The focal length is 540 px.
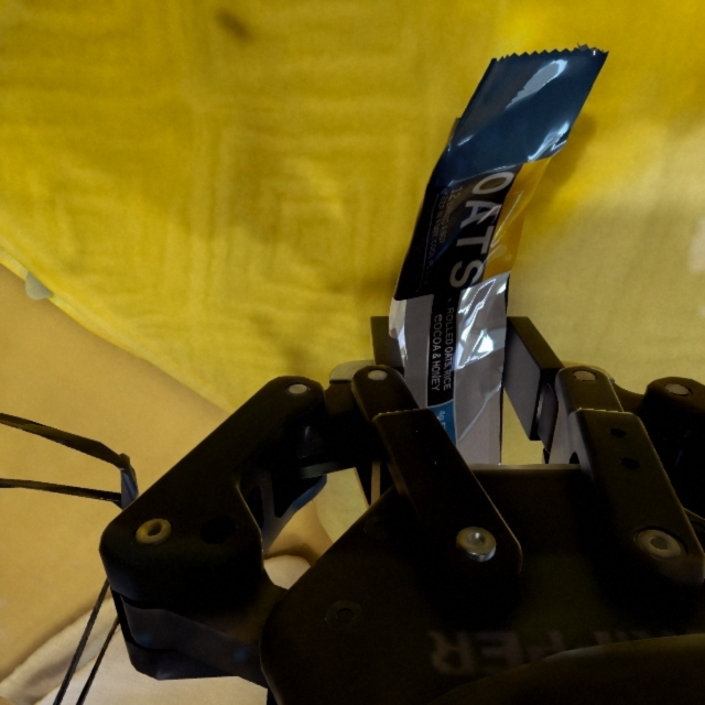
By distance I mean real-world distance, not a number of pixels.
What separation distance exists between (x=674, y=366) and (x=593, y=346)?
3.4 cm

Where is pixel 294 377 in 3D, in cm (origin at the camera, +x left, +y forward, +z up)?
(1.3, 12.5, -0.6)

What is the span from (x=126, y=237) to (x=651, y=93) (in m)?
0.174

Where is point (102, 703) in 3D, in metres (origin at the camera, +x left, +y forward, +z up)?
(0.138, 0.299, -0.194)

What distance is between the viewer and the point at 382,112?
0.558 ft

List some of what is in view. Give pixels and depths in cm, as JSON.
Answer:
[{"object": "snack bar wrapper", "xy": [427, 322], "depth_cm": 14.5}]

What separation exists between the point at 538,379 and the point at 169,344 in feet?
0.432

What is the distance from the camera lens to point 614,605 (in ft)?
0.240

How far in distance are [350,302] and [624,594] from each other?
0.138m

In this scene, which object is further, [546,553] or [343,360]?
[343,360]

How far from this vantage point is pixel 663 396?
118mm

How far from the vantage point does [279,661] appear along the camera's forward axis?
0.067m

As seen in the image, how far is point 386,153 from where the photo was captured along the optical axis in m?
0.176

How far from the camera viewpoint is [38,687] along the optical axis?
0.299 meters

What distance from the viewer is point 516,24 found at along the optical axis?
0.520ft

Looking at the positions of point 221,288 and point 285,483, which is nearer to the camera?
point 285,483

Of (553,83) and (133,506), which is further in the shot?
(553,83)

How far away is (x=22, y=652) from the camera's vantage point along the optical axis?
0.294m
